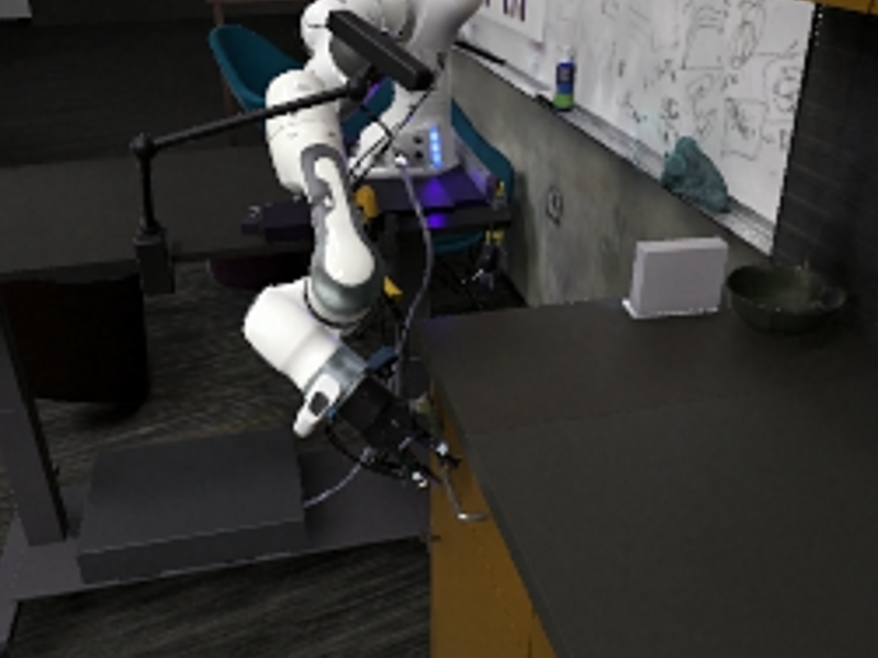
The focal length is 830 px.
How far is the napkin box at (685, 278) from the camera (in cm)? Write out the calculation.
Physical size ≈ 14.2 cm
Edges: (634, 278), (724, 278)
Apparent size = 724 − 634 = 90 px
Depth = focal length × physical size / apparent size = 830 × 14.2 / 90 = 131.0 cm
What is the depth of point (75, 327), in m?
2.458
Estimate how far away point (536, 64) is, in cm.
272.2
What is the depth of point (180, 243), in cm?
139.8
